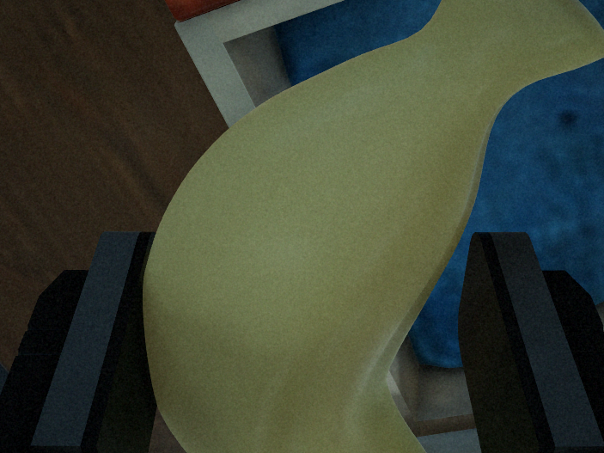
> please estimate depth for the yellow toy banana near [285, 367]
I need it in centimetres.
9.0 cm
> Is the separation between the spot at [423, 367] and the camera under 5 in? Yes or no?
no
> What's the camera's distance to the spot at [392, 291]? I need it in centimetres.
8.4 cm
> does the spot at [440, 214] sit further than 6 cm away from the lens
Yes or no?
yes
